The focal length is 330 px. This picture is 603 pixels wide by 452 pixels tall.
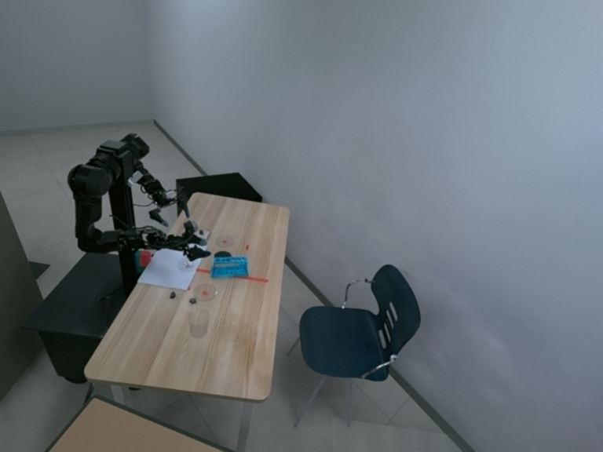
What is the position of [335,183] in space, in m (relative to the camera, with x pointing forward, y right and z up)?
(2.058, 0.215, 0.269)

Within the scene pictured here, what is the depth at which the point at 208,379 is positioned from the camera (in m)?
1.09

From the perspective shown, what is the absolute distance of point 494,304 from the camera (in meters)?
1.46

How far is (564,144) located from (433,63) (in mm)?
607

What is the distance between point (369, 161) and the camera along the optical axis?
180.8 centimetres

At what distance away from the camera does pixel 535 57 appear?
1135 millimetres

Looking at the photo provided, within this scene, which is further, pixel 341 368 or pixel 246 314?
pixel 341 368

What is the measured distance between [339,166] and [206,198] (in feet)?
2.71

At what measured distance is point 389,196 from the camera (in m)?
1.76

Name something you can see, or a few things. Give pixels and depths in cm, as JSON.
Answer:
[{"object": "clear beaker", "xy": [199, 329], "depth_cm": 117.0}, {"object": "blue test tube rack", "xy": [234, 271], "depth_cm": 149.5}, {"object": "white paper sheet", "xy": [166, 263], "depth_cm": 148.2}, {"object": "clear petri dish", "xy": [202, 289], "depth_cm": 139.4}]

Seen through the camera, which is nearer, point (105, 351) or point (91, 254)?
point (105, 351)

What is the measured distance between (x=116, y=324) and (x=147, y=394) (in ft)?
2.50

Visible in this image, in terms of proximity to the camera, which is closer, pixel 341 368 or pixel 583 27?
pixel 583 27

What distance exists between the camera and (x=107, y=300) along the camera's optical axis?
4.980 ft

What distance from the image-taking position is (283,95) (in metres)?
2.25

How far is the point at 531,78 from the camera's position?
3.792 feet

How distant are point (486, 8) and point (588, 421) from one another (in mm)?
1627

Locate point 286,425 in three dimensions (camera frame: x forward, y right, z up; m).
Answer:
(1.724, -0.081, -1.053)
